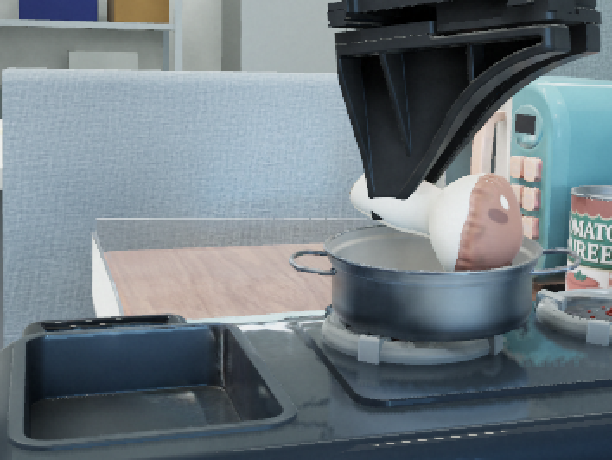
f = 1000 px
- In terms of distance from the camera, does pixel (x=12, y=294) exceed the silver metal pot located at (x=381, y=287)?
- yes
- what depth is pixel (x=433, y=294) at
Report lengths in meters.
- 0.409 m
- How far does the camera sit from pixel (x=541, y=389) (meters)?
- 0.396 m
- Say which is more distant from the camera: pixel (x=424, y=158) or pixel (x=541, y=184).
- pixel (x=541, y=184)
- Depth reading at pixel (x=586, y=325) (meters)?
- 0.458 m
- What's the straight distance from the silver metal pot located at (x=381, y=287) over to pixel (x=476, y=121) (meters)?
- 0.087 m
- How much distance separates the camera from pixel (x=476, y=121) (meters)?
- 0.436 m
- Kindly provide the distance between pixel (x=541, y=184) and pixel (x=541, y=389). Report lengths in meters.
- 0.361 m
